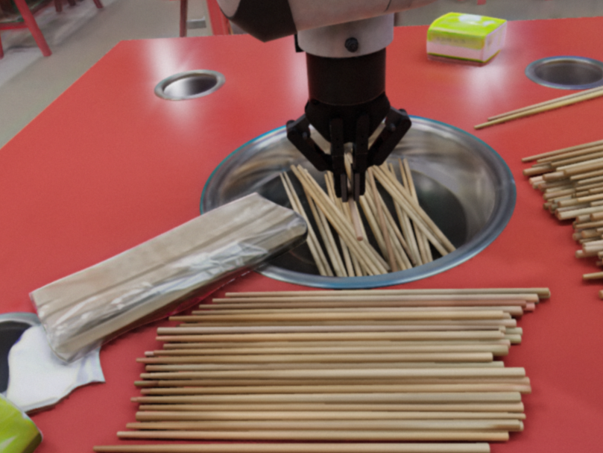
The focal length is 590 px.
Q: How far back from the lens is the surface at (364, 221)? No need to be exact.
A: The surface at (364, 221) sits about 30 inches away.
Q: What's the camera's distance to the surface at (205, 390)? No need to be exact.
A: It's roughly 18 inches from the lens.
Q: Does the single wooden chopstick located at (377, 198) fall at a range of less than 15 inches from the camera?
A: No
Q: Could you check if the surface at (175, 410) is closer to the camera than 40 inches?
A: Yes
